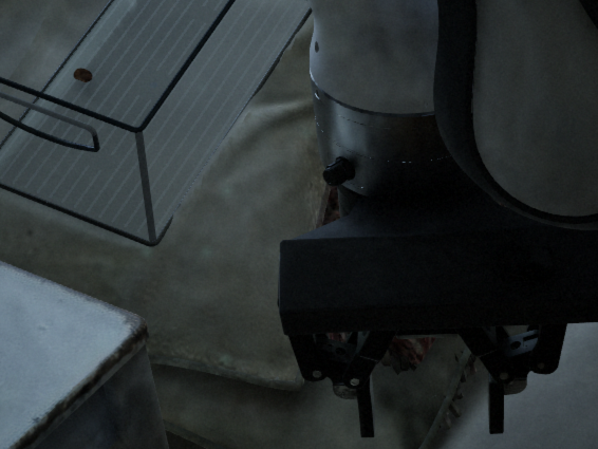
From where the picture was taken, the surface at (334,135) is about 664 mm away.
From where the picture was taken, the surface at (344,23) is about 620 mm away.
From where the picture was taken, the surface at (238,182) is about 1045 mm away.
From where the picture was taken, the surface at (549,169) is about 522 mm away.
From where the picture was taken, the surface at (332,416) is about 1012 mm away.
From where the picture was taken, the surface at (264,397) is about 1026 mm away.
